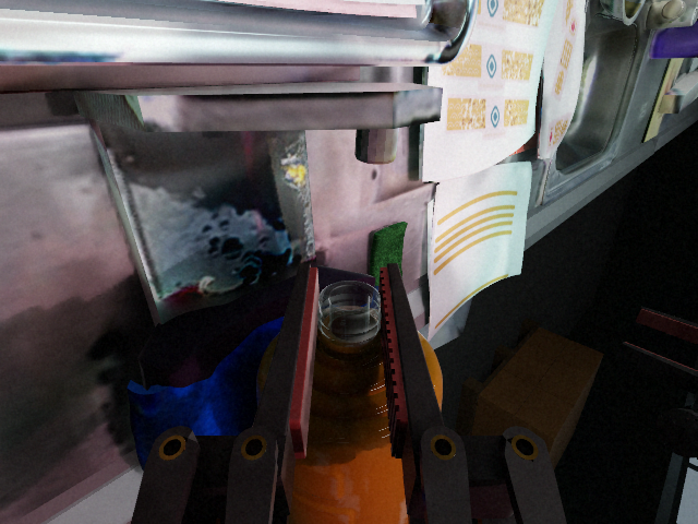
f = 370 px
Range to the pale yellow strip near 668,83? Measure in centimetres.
About 103 cm.
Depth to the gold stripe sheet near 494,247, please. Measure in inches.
Somewhere near 19 in.
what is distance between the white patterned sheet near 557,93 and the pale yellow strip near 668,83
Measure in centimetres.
About 89 cm.
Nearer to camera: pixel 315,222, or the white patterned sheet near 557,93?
Pixel 315,222, it seems.
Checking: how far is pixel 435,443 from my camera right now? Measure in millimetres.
Its depth is about 90 mm.
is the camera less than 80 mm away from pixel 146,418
Nope.
